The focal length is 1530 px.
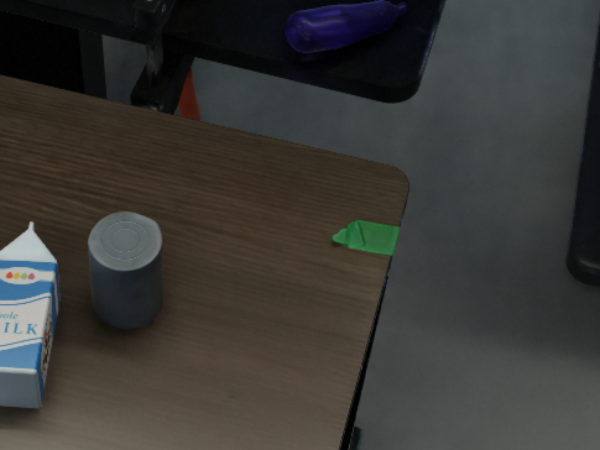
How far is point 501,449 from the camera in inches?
66.42

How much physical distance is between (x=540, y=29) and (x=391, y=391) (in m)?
0.613

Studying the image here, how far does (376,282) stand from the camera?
3.115 feet

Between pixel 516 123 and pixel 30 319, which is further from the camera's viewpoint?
pixel 516 123

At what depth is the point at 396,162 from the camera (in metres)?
1.920

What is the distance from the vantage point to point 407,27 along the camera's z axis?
3.456 ft

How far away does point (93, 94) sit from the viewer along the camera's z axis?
4.144 feet

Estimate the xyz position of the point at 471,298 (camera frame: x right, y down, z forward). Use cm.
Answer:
(20.2, 8.7, 180.4)

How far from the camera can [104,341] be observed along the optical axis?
2.988 feet

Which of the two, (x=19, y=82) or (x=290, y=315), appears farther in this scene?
(x=19, y=82)

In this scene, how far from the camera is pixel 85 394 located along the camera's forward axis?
0.888 metres

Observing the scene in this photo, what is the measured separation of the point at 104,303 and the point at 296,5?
278 mm

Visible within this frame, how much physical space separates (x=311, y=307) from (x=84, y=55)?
376 mm

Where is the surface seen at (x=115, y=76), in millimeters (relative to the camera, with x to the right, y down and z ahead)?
(-239, -193, 1977)

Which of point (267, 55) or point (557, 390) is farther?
point (557, 390)

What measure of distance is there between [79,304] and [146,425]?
0.308 ft

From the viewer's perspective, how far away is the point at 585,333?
5.857ft

